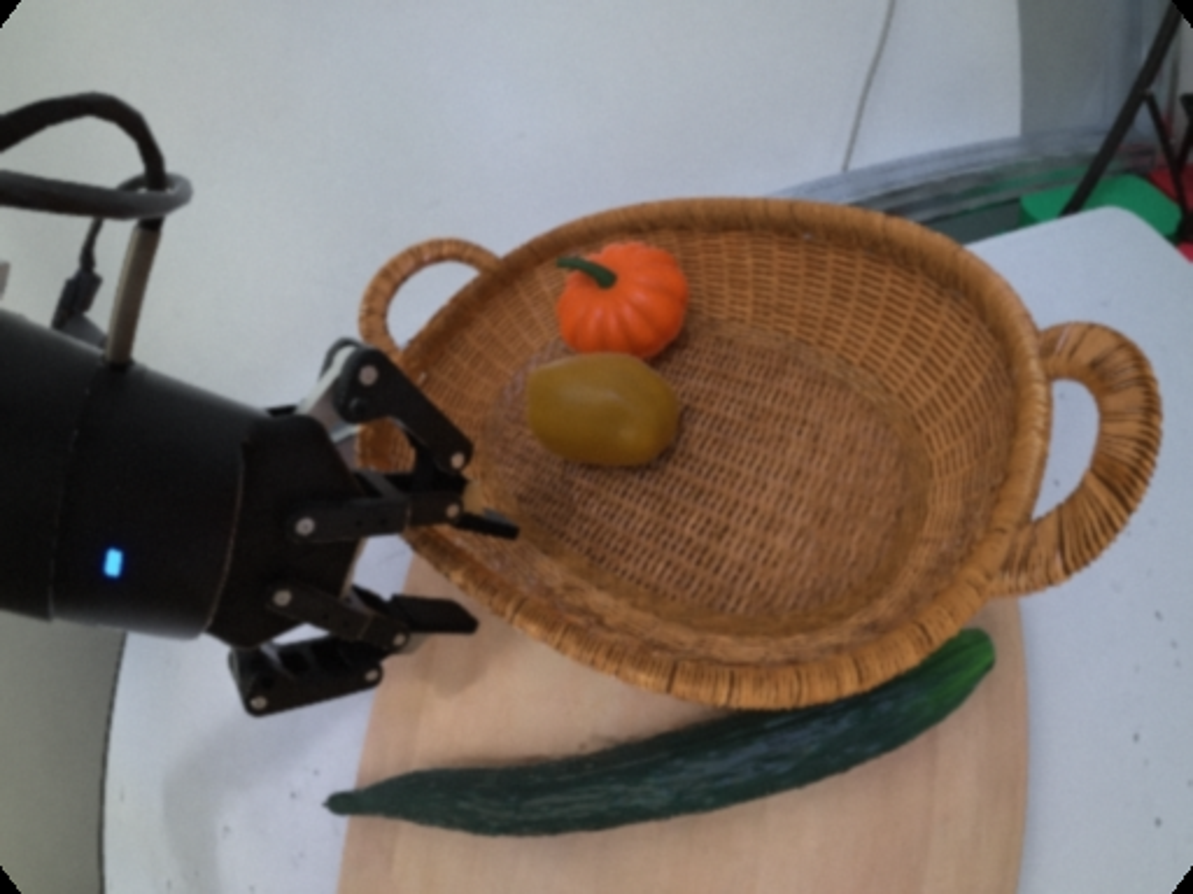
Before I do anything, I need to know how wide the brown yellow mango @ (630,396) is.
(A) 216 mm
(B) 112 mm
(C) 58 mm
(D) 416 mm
C
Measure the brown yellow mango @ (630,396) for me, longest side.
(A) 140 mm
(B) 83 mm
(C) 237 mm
B
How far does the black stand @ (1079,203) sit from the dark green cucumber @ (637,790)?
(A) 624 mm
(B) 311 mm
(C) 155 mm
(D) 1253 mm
A
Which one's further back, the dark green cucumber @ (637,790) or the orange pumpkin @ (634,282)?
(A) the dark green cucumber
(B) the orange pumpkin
B
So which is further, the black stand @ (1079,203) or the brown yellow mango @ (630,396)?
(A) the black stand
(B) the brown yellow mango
A
